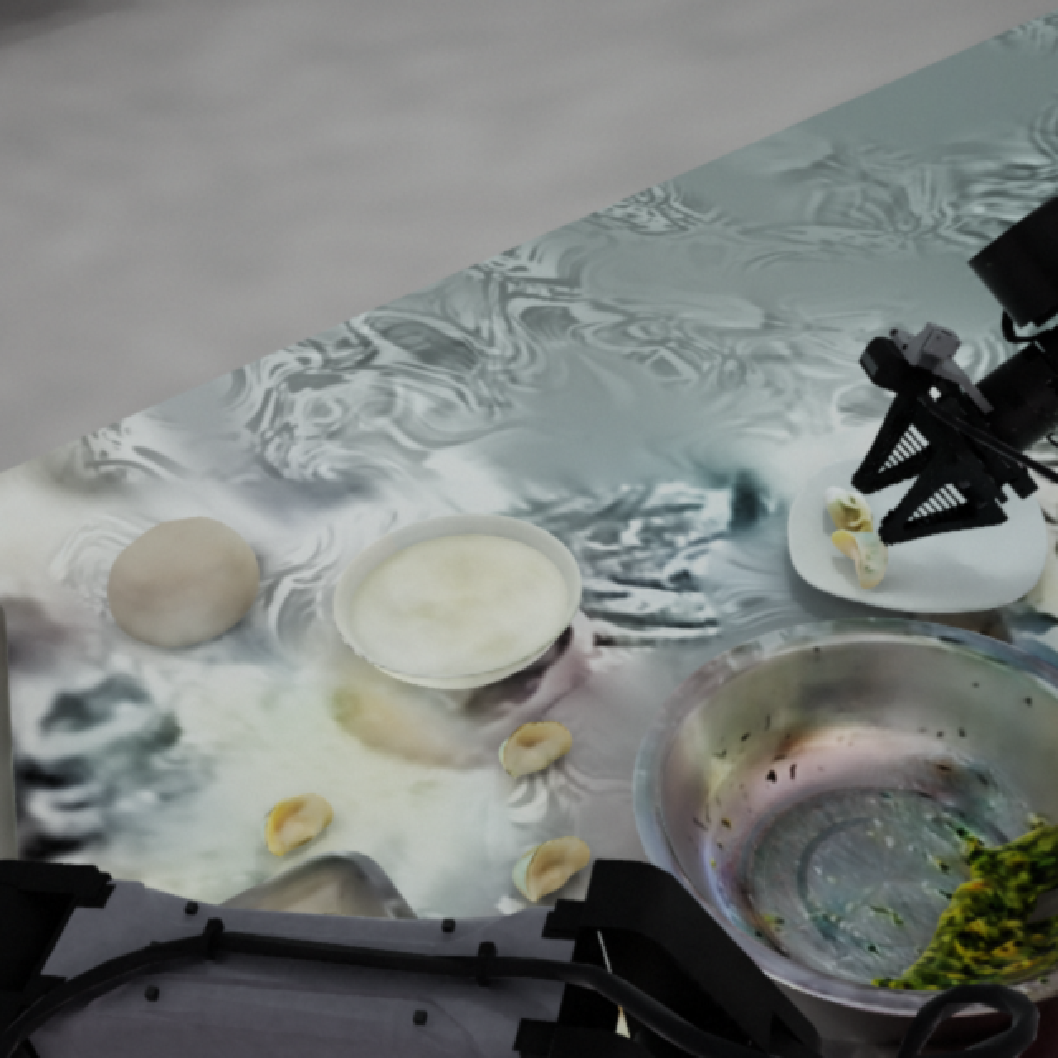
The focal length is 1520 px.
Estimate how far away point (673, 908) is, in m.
0.47
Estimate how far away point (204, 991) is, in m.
0.48
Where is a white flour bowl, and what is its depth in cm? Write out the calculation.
Pixel: (394, 538)
Opposite edges: (332, 600), (579, 600)
Size in pixels = 579 − 332 = 247 px
True size ≈ 18.1 cm
Depth = focal length × true size / size in pixels = 1520 × 18.1 / 247 = 111.4 cm
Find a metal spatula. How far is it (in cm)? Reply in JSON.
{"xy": [1045, 905], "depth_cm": 85.3}
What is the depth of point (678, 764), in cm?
92.1
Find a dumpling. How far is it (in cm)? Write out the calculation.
Pixel: (541, 865)
Opposite edges: (517, 889), (581, 841)
Size in pixels = √((581 − 517)² + (889 − 841)²) = 80 px
True size ≈ 5.0 cm
Depth = focal length × true size / size in pixels = 1520 × 5.0 / 80 = 95.0 cm
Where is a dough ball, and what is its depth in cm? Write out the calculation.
Pixel: (164, 566)
Opposite edges: (114, 616), (250, 548)
Size in pixels = √((250 − 114)² + (616 − 548)²) = 152 px
True size ≈ 11.8 cm
Depth = focal length × true size / size in pixels = 1520 × 11.8 / 152 = 118.0 cm
